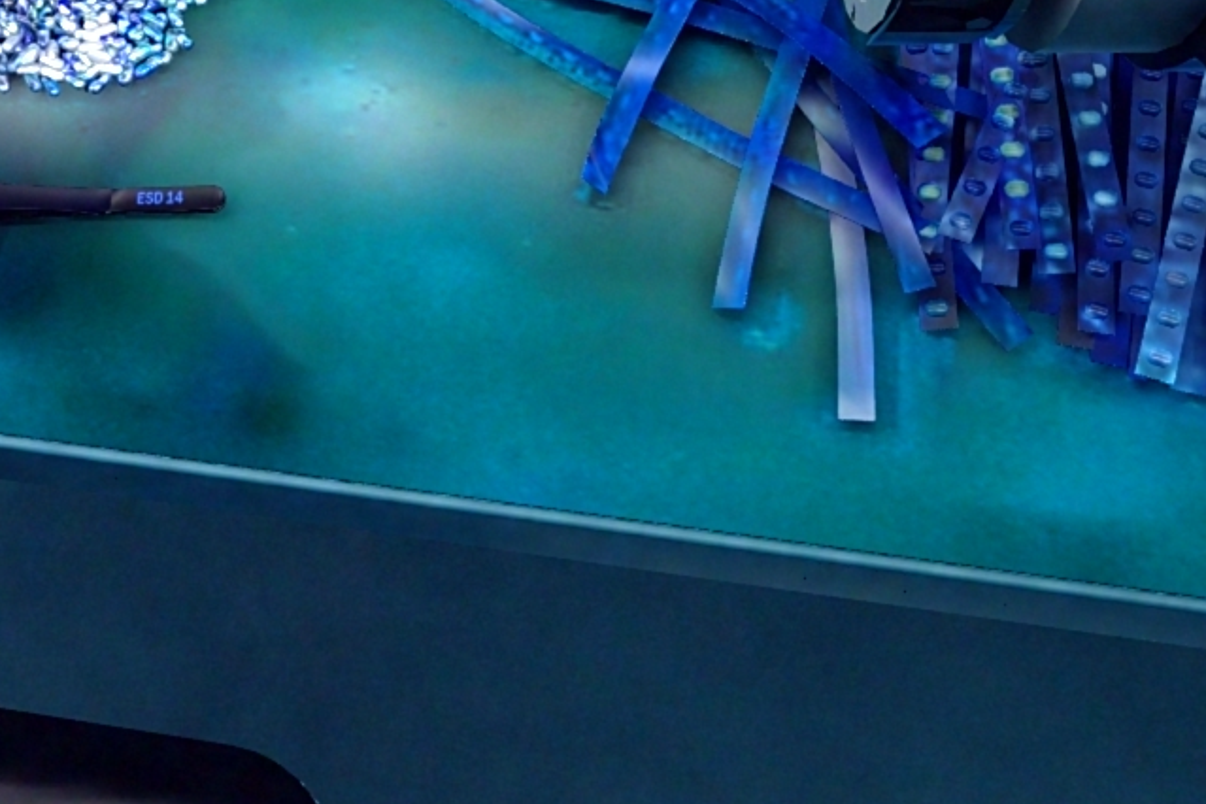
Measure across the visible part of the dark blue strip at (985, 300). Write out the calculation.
Physical size ≈ 2.6 cm
Edges: (953, 263), (1021, 343)
Size in pixels = sqrt((1021 - 953)^2 + (343 - 263)^2) = 105 px
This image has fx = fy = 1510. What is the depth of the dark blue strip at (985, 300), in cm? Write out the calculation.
Distance = focal length * physical size / size in pixels = 1510 * 2.6 / 105 = 37.4 cm
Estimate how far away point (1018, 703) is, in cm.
106.8
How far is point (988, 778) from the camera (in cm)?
104.7
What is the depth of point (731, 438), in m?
0.37
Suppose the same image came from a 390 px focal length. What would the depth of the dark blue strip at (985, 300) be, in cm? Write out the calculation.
Distance = focal length * physical size / size in pixels = 390 * 2.6 / 105 = 9.7 cm
